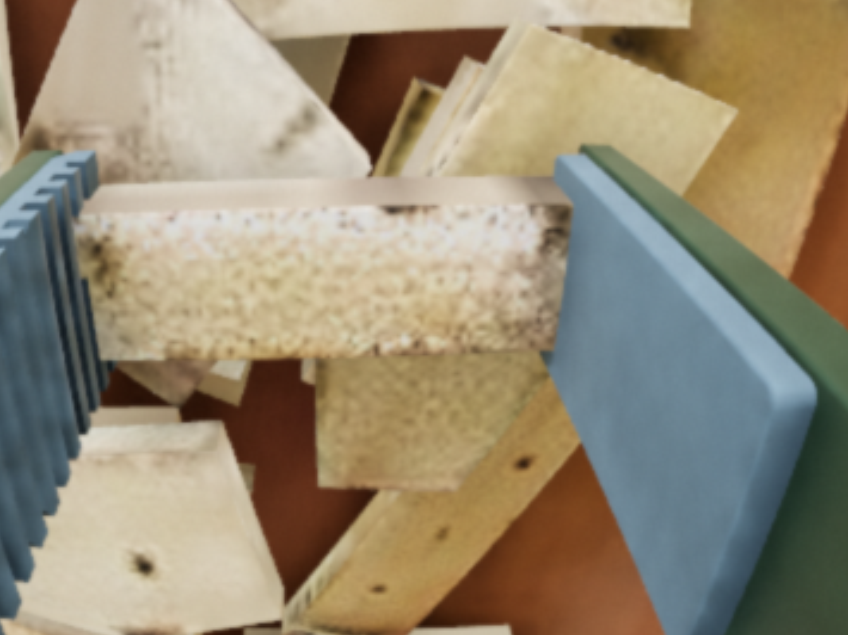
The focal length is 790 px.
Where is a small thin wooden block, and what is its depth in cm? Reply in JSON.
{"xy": [283, 275], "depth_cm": 7.5}
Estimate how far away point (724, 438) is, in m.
0.043
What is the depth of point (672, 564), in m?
0.049
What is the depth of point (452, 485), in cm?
10.1
